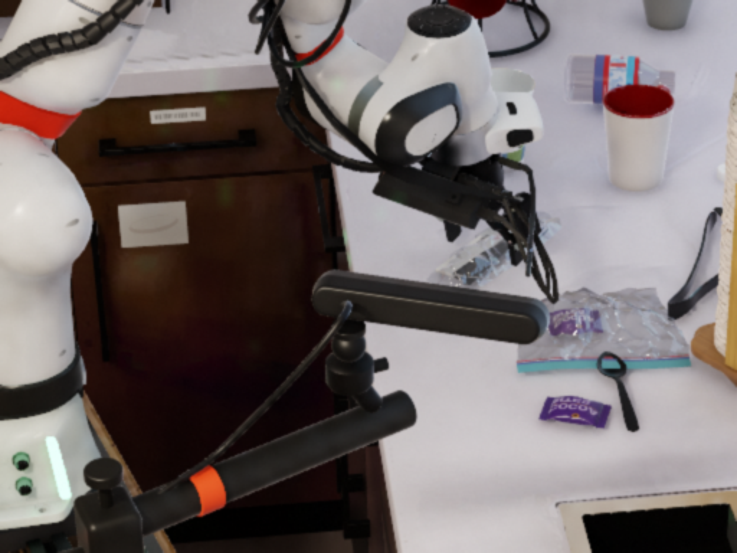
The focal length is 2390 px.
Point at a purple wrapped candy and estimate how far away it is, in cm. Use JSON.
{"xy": [585, 408], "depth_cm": 249.3}
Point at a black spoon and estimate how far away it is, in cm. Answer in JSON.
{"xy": [629, 422], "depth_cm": 249.1}
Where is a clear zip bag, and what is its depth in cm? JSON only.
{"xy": [599, 330], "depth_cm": 262.0}
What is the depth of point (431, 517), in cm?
236.9
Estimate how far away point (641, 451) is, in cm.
245.5
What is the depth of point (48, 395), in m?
2.320
